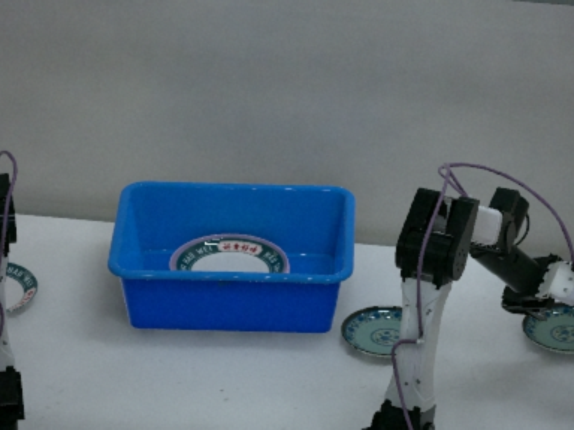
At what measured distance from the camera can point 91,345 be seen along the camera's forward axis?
14.265 feet

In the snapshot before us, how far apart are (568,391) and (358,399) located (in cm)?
33.5

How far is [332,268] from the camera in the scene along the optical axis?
4.554 meters

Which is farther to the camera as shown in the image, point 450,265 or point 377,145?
point 377,145

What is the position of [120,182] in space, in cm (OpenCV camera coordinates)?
(-29.1, -5.6, 469.8)

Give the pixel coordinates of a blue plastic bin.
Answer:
[314, 229]

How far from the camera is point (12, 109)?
15.292 ft

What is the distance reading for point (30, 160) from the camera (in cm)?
470.6

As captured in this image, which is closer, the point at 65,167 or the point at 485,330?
the point at 485,330

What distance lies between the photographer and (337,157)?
4.596 m

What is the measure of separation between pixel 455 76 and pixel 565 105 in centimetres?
19.0

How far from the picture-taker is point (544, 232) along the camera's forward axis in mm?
4598

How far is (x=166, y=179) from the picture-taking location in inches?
184.17

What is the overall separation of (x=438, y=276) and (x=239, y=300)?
1.942 ft

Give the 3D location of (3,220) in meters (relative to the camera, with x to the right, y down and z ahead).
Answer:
(-0.406, 0.007, 3.849)

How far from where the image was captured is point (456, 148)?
4547 mm

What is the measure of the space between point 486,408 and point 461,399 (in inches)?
1.80
